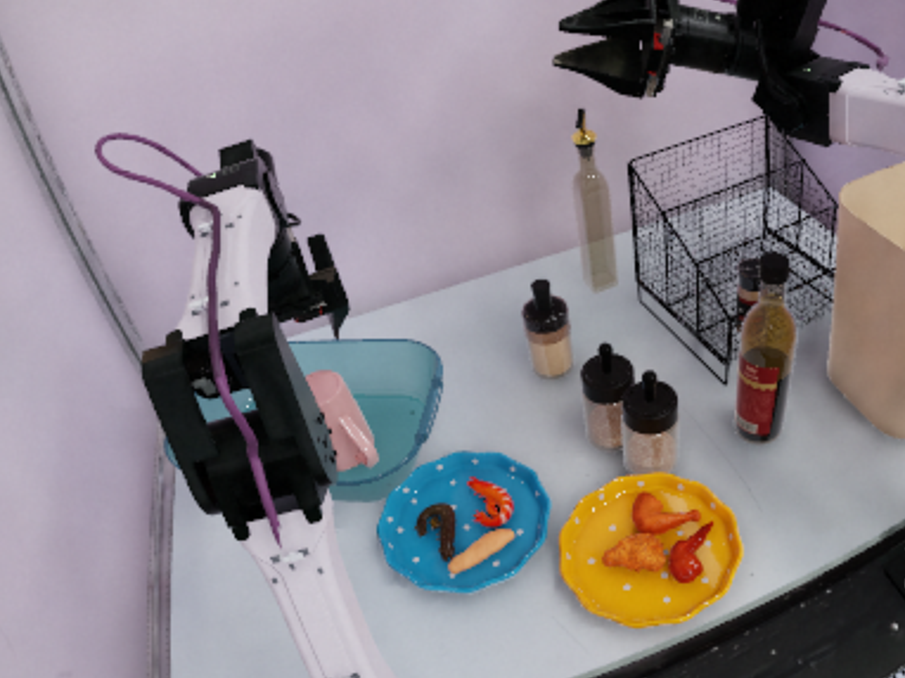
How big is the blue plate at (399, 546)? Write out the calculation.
True size ≈ 19.6 cm
Edge pixels: (383, 553), (546, 490)
Size in the image = √((546 - 383)² + (553 - 490)²) = 175 px
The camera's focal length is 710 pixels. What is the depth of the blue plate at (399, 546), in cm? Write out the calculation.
Depth = focal length · true size / size in the image = 710 · 19.6 / 175 = 79.5 cm
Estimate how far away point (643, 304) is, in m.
1.034
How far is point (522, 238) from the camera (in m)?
1.189
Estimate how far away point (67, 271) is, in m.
0.935
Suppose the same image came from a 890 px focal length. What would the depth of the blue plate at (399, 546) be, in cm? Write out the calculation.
Depth = focal length · true size / size in the image = 890 · 19.6 / 175 = 99.7 cm
